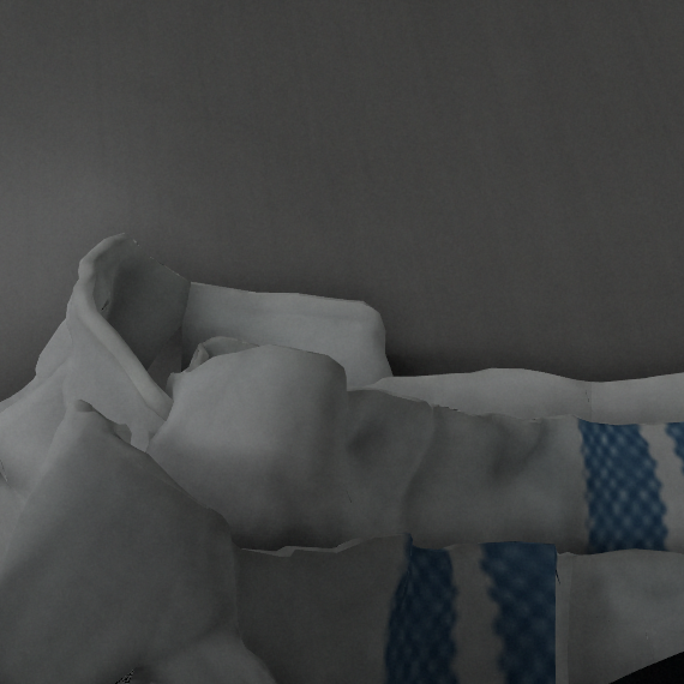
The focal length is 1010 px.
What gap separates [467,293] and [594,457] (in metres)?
0.051

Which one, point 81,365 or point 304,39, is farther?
point 304,39

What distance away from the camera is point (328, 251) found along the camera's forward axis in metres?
0.170

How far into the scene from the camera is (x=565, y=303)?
16.6cm

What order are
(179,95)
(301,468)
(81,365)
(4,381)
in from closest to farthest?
(301,468) < (81,365) < (4,381) < (179,95)

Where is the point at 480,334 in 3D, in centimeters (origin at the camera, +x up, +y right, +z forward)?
(0.1, 2.2, 16.3)

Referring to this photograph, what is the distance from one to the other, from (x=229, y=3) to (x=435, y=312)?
79 mm

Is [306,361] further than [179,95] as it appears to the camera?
No

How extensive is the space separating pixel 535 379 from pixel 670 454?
0.027m

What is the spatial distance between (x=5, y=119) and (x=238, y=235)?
5.1 cm

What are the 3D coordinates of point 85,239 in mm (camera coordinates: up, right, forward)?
(17, -44, 170)

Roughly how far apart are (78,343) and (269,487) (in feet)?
0.120

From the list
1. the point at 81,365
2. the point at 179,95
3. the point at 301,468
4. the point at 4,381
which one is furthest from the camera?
the point at 179,95

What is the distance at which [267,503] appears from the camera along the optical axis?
0.233ft

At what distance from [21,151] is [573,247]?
98mm

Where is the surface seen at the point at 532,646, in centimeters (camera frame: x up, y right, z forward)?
(-2.7, 1.7, 9.1)

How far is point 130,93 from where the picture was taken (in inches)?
7.31

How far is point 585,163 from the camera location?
0.589ft

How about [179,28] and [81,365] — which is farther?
[179,28]

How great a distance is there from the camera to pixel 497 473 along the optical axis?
0.113 metres

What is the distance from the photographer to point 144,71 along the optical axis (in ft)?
0.618

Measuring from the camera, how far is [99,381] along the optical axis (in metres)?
0.100

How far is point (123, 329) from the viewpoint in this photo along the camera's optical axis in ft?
0.426
